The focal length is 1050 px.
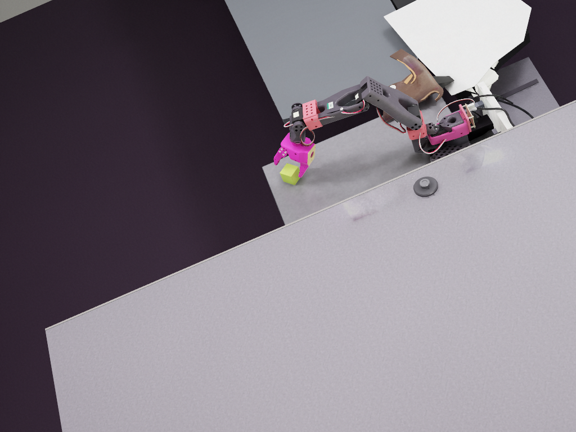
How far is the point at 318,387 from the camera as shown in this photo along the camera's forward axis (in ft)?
5.29

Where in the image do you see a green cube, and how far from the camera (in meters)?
[291, 178], 2.221 meters

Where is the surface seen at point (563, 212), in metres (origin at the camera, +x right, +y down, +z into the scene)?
(0.443, -0.005, 1.683)

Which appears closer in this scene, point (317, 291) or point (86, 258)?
point (317, 291)

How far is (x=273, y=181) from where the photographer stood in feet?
7.42

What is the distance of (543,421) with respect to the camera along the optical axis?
1.47 m

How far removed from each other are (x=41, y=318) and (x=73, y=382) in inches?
59.86

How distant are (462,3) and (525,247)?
105.8cm

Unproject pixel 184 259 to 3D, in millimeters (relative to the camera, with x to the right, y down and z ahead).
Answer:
(-317, 133, 3202)

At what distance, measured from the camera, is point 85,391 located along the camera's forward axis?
1.73m

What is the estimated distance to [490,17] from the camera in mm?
2494

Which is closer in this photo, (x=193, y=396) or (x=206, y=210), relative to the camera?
(x=193, y=396)

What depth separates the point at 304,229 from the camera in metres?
1.81

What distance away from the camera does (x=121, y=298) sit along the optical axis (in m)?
1.84

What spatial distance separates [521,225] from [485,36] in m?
0.89

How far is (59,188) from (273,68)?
1.19 m

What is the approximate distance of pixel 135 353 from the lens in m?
1.75
